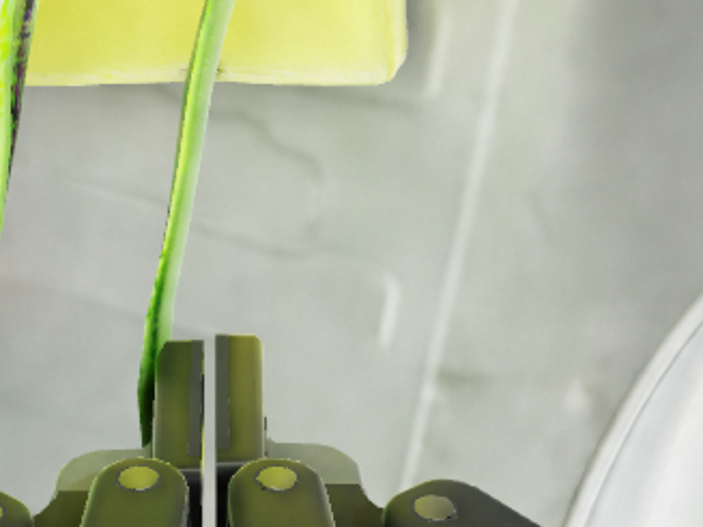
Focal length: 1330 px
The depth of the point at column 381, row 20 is 9.1 inches.
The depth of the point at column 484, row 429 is 11.0 inches.
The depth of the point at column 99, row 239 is 11.5 inches.
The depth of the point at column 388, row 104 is 10.3 inches.
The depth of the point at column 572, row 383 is 10.6 inches.
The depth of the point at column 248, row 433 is 6.9 inches.
